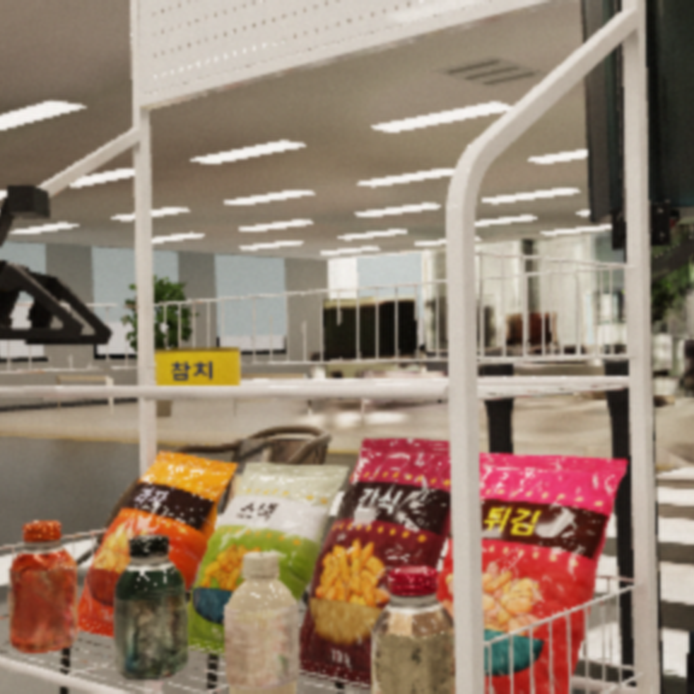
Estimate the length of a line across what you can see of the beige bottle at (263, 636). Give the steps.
Actual size ≈ 6.2 cm
Endpoints: (224, 636), (298, 636)
Apparent size = 298 - 224 = 74 px
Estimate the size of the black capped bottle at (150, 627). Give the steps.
Actual size ≈ 11.0 cm
Endpoints: (150, 557), (150, 678)
Apparent size = 678 - 557 = 121 px
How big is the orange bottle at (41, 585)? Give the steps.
Actual size ≈ 11.1 cm
Endpoints: (40, 542), (44, 652)
Apparent size = √((44 - 40)² + (652 - 542)²) = 110 px
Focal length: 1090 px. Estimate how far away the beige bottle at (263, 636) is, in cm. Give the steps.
Distance from the camera = focal length · actual size / apparent size = 1090 · 6.2 / 74 = 91.3 cm
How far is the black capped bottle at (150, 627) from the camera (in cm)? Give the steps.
Distance from the camera = focal length · actual size / apparent size = 1090 · 11.0 / 121 = 99.1 cm
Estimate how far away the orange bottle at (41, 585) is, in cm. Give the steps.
Distance from the camera = focal length · actual size / apparent size = 1090 · 11.1 / 110 = 110.0 cm
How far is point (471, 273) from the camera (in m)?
0.726
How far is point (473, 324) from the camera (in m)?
0.727
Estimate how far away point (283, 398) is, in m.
0.839
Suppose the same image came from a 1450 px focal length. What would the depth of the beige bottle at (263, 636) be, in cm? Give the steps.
Distance from the camera = focal length · actual size / apparent size = 1450 · 6.2 / 74 = 121.5 cm
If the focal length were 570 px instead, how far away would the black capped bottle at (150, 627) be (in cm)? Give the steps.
Distance from the camera = focal length · actual size / apparent size = 570 · 11.0 / 121 = 51.8 cm
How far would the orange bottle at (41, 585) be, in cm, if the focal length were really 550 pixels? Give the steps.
Distance from the camera = focal length · actual size / apparent size = 550 · 11.1 / 110 = 55.5 cm
